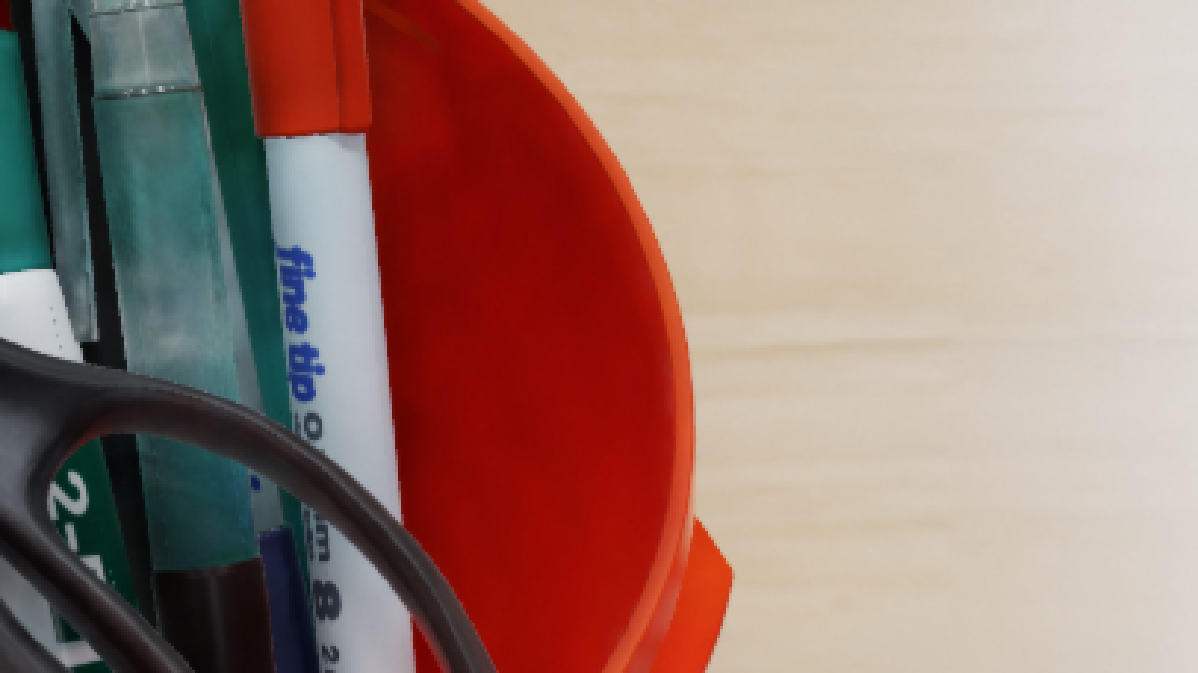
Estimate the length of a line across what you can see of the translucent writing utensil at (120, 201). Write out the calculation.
Physical size ≈ 1.6 cm
Edges: (50, 211), (212, 190)
Apparent size = √((212 - 50)² + (211 - 190)²) = 163 px
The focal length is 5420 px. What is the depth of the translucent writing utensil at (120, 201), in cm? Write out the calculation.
Depth = focal length × physical size / apparent size = 5420 × 1.6 / 163 = 53.2 cm
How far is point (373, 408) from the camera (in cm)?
53.7
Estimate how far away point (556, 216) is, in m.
0.541
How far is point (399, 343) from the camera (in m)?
0.570
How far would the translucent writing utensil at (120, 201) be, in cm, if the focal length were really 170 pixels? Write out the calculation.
Depth = focal length × physical size / apparent size = 170 × 1.6 / 163 = 1.7 cm
